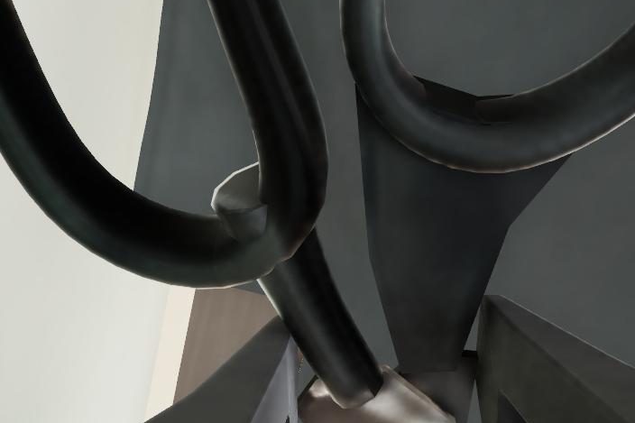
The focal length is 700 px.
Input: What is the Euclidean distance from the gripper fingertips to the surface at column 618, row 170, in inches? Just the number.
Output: 3.3
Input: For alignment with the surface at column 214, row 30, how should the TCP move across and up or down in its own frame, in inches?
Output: 1.4 left, 1.3 up
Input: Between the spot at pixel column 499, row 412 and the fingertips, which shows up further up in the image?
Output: the fingertips
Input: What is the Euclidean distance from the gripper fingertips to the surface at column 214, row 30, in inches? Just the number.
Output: 3.2
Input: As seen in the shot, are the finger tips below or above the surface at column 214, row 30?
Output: below
